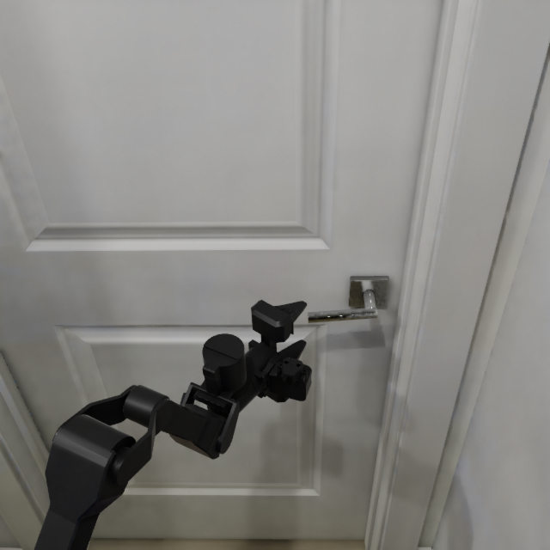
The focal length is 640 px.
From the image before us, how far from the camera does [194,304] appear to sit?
1.115m

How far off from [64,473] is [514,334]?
659 millimetres

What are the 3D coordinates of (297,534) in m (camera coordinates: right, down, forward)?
(0.060, 0.690, 1.690)

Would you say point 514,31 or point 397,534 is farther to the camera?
point 397,534

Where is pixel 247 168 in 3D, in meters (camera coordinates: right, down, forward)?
(-0.041, -0.154, 0.927)

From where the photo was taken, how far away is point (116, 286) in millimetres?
1090

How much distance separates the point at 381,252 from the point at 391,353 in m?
0.252

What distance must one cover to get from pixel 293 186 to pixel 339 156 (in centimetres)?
8.4

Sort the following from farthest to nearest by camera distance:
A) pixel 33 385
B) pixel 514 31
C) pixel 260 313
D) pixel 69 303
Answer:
1. pixel 33 385
2. pixel 69 303
3. pixel 260 313
4. pixel 514 31

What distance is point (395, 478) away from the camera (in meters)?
1.298

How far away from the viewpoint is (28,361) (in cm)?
122.8

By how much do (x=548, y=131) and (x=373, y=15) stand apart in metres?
0.258

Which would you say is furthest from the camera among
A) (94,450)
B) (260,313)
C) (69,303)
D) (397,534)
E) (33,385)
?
(397,534)

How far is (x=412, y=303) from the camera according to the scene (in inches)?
41.20

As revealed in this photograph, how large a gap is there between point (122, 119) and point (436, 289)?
511mm

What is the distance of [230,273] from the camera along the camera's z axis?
1.065 m

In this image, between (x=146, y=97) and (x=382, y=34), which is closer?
(x=382, y=34)

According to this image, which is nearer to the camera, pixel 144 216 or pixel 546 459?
pixel 546 459

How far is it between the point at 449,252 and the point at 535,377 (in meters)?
0.206

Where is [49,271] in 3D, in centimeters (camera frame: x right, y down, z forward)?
(-37.9, -0.5, 107.0)

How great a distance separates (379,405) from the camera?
1.301 m

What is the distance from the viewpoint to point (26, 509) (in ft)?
4.625

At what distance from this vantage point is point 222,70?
827 millimetres
